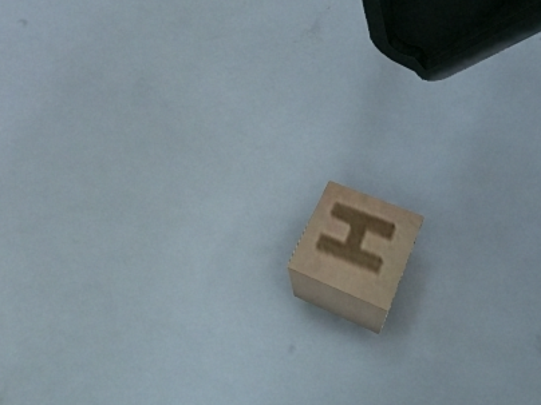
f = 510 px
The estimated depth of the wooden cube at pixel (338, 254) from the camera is 14.1 cm.
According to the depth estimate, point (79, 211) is 18.9 cm from the camera.
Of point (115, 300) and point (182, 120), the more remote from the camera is point (182, 120).
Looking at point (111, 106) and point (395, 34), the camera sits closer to point (395, 34).
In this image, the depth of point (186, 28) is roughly 22.4 cm.
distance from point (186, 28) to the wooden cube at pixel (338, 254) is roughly 13.6 cm
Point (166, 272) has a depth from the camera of 17.6 cm.
